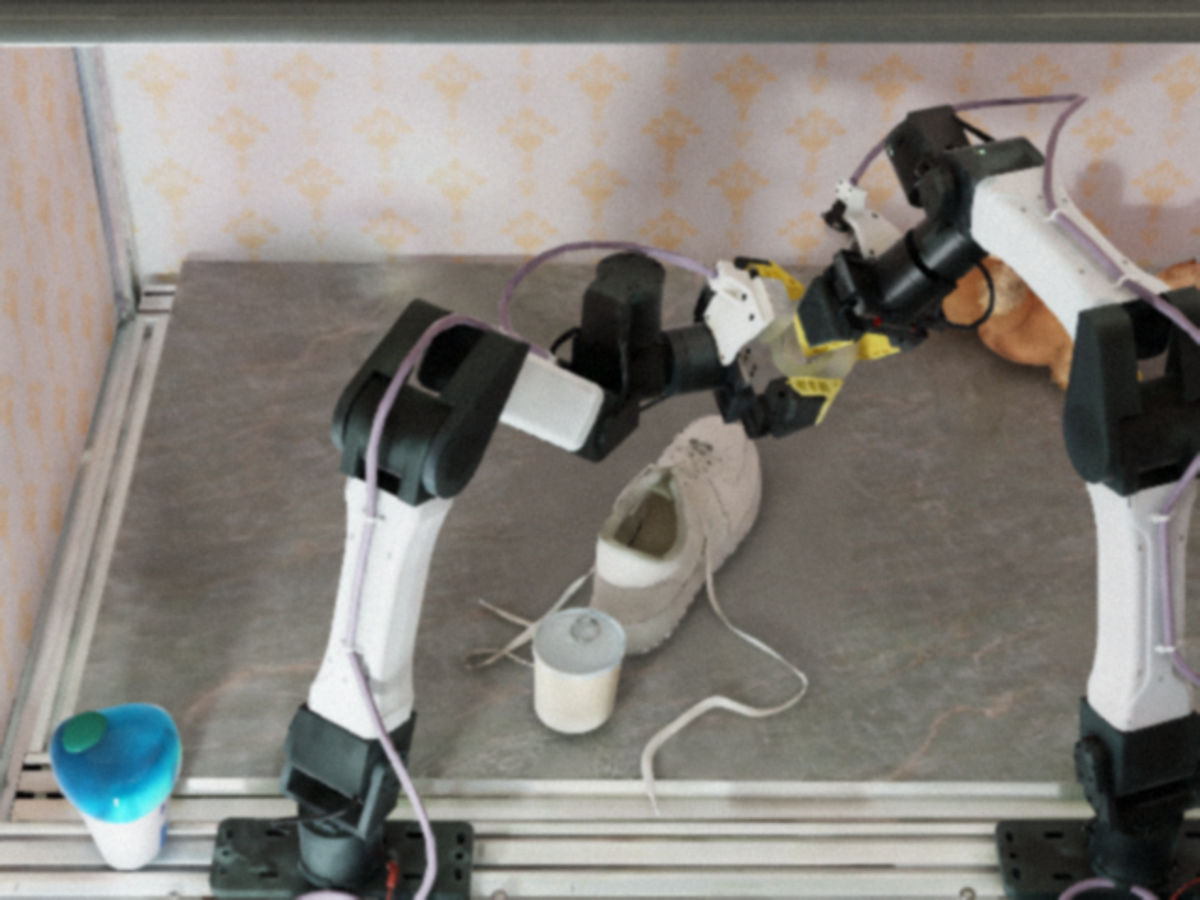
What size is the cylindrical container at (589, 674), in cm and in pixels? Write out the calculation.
Actual size ≈ 10.3 cm
Opposite edges: (579, 607), (579, 733)
Size in the image = 733 − 607 = 126 px
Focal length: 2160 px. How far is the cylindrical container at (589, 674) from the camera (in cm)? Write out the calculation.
Depth = focal length × actual size ÷ size in the image = 2160 × 10.3 ÷ 126 = 176.6 cm
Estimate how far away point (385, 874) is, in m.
1.654
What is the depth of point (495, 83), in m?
2.139
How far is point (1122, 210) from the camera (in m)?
2.248
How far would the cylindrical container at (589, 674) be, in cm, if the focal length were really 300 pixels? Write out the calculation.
Depth = focal length × actual size ÷ size in the image = 300 × 10.3 ÷ 126 = 24.5 cm
